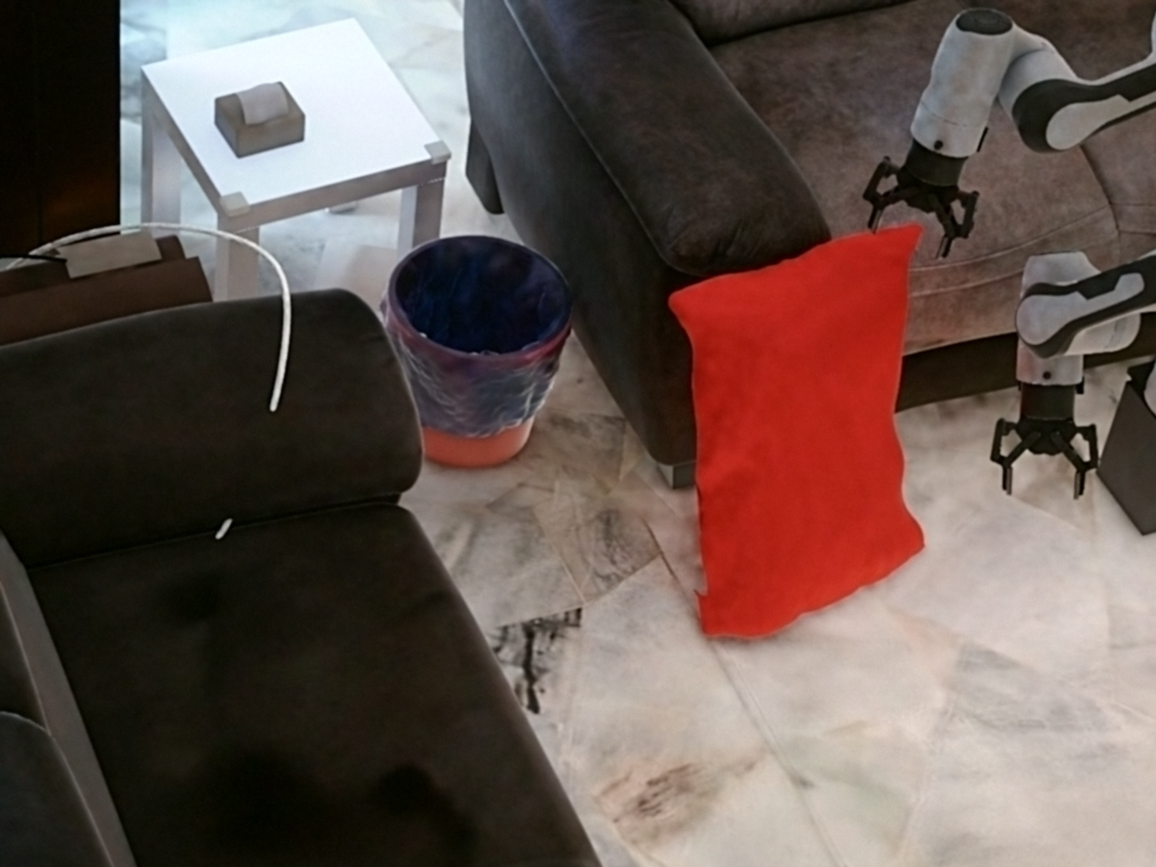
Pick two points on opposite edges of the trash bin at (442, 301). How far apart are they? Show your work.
Actual size ~ 32.8 cm
Edges: (454, 235), (520, 448)
Size in pixels = sqrt((520 - 454)**2 + (448 - 235)**2) = 223 px
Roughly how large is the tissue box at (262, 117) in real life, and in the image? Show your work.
Actual size ~ 12.4 cm
Edges: (218, 130), (300, 107)
Size in pixels = sqrt((300 - 218)**2 + (130 - 107)**2) = 85 px
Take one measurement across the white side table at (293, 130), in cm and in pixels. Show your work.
Actual size ~ 47.2 cm
Edges: (141, 111), (451, 151)
Size in pixels = sqrt((451 - 141)**2 + (151 - 111)**2) = 313 px
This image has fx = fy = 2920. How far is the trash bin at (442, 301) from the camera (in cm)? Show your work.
Distance = focal length * actual size / size in pixels = 2920 * 32.8 / 223 = 429.5 cm
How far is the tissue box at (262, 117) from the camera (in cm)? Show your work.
Distance = focal length * actual size / size in pixels = 2920 * 12.4 / 85 = 426.0 cm
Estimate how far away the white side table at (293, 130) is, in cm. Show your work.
Distance = focal length * actual size / size in pixels = 2920 * 47.2 / 313 = 440.3 cm
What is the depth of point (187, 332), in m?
3.598
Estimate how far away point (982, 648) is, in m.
4.192
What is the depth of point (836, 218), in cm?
411.1
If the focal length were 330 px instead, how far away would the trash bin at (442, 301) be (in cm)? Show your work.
Distance = focal length * actual size / size in pixels = 330 * 32.8 / 223 = 48.5 cm
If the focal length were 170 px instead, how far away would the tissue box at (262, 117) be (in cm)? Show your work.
Distance = focal length * actual size / size in pixels = 170 * 12.4 / 85 = 24.8 cm
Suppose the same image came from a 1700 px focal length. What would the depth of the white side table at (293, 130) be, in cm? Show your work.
Distance = focal length * actual size / size in pixels = 1700 * 47.2 / 313 = 256.4 cm
